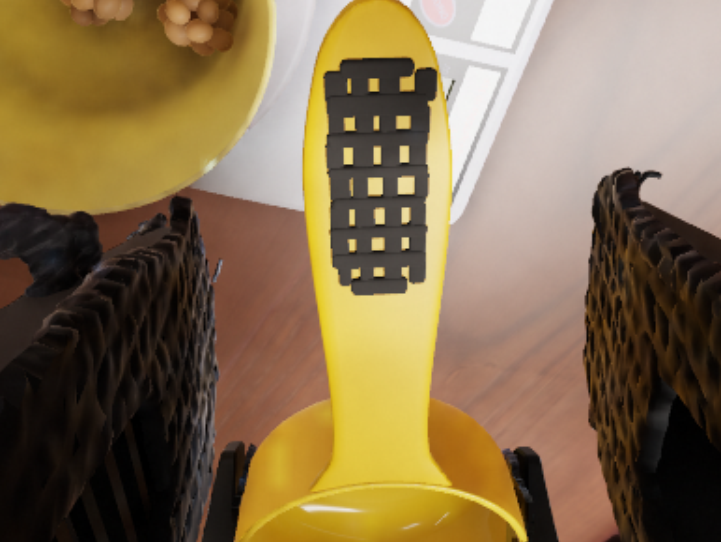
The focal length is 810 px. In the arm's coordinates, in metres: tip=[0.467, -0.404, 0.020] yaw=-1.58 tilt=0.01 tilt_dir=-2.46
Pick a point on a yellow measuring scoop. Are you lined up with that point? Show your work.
Yellow measuring scoop: at (327, 466)
Going straight down, the gripper lands at: (391, 149)
Gap right in the picture ≈ -0.010 m
Gap up in the picture ≈ -0.069 m
Picture right, in the arm's axes = (cos(yaw), sin(yaw)) = (cos(-1.58), sin(-1.58)) = (-0.009, -1.000)
Picture up, in the arm's axes = (-sin(yaw), cos(yaw)) = (1.000, -0.009)
Move = gap right × picture right + gap up × picture up = -0.010 × (-0.009, -1.000) + (-0.069) × (1.000, -0.009) = (-0.069, 0.011) m
New position = tip + move = (0.467, -0.404) + (-0.069, 0.011) = (0.398, -0.393) m
Distance to move = √((-0.069)² + 0.011²) = 0.070 m
Lined up (within 0.02 m)? 0.070 ≥ 0.02, so no
